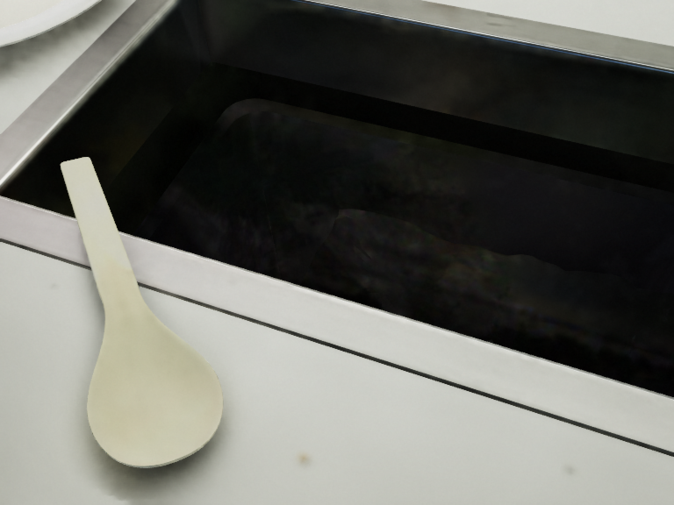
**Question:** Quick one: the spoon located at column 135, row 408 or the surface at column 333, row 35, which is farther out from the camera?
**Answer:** surface at column 333, row 35

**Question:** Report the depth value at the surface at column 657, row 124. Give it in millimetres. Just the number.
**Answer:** 318

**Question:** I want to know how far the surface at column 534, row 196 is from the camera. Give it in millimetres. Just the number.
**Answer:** 644

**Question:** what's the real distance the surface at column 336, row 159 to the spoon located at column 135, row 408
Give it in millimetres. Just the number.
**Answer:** 514

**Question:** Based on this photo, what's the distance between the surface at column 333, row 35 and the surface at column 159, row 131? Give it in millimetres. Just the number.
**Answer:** 321

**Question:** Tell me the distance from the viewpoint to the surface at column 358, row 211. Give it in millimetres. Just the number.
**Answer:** 717

